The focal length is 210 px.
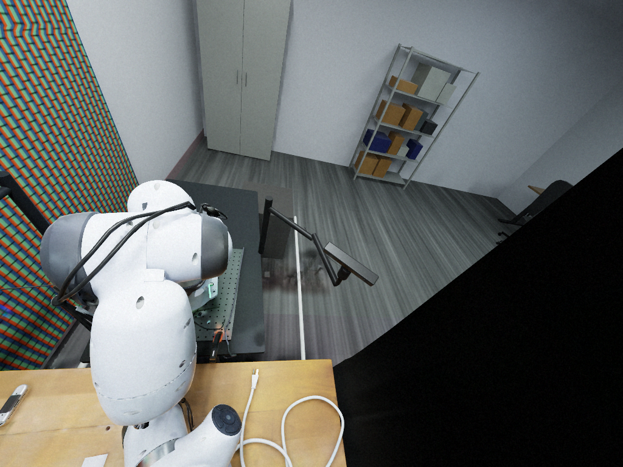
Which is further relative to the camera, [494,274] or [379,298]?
[379,298]

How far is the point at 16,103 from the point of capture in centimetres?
87.0

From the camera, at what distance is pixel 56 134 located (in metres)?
1.043

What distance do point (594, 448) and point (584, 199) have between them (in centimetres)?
28.3

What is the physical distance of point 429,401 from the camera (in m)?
0.444

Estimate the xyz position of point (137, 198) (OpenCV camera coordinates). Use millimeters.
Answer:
(-278, -56, 341)

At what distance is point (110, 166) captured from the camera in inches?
55.34

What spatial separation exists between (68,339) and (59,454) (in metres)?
1.095

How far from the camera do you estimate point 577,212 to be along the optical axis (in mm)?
263

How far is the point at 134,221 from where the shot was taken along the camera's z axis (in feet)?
0.922

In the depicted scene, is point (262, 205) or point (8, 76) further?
point (262, 205)

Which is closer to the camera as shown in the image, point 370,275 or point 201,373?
point 370,275

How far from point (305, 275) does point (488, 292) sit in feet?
5.703

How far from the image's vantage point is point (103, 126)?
51.83 inches

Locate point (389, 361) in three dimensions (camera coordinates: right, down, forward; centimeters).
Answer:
(20.7, 33.9, 56.5)

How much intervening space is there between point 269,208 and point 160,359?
0.721 m

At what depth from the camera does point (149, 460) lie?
0.348 metres
